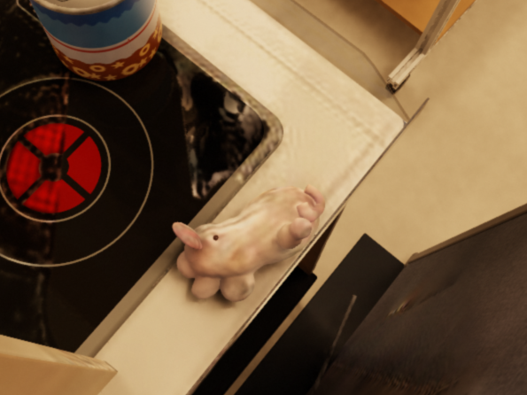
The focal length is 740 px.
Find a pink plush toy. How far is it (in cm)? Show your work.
Pixel: (262, 225)
Opposite edges: (179, 271), (318, 222)
Span in pixels = √((318 - 179)² + (271 - 222)²) = 147 px
Physical span ≈ 7.5 cm
Distance from the camera = focal length · physical span / span in pixels = 740 · 7.5 / 147 = 37.8 cm
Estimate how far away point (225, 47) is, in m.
0.432
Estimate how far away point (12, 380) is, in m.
0.197
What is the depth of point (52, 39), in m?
0.388
